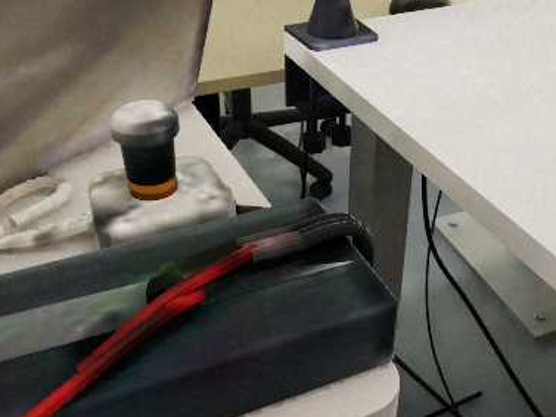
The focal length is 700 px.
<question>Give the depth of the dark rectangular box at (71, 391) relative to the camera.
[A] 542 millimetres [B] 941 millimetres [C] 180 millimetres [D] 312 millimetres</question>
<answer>D</answer>
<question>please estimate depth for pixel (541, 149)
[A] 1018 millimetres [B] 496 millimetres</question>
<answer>B</answer>
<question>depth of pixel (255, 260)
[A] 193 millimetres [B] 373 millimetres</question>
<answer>B</answer>
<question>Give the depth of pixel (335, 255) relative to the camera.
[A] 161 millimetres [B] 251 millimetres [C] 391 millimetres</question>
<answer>C</answer>
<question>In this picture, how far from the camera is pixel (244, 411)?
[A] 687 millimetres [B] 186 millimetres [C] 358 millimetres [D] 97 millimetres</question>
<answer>C</answer>
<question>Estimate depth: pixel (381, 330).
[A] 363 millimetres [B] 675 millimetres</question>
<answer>A</answer>
